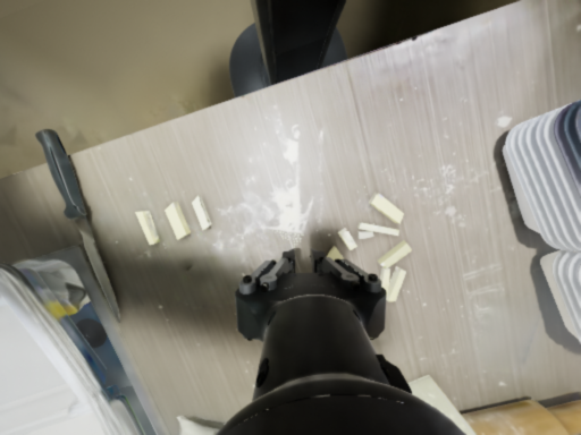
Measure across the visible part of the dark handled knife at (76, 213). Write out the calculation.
Physical size: about 25.5 cm
Edges: (45, 129), (110, 306)
Size in pixels = sqrt((110 - 45)^2 + (306 - 129)^2) = 189 px
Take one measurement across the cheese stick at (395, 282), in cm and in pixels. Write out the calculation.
Physical size: about 5.0 cm
Edges: (389, 301), (401, 268)
Size in pixels = sqrt((401 - 389)^2 + (301 - 268)^2) = 35 px
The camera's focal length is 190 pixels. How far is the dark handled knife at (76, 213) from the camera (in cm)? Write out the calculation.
Distance = focal length * physical size / size in pixels = 190 * 25.5 / 189 = 25.6 cm
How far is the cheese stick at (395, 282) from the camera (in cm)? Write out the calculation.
Distance = focal length * physical size / size in pixels = 190 * 5.0 / 35 = 27.1 cm
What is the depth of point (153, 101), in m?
1.112
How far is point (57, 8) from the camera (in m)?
1.048
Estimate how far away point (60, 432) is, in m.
0.299
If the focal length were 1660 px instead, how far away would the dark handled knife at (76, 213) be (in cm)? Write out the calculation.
Distance = focal length * physical size / size in pixels = 1660 * 25.5 / 189 = 224.0 cm
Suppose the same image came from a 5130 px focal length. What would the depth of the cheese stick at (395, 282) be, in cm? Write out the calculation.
Distance = focal length * physical size / size in pixels = 5130 * 5.0 / 35 = 732.9 cm
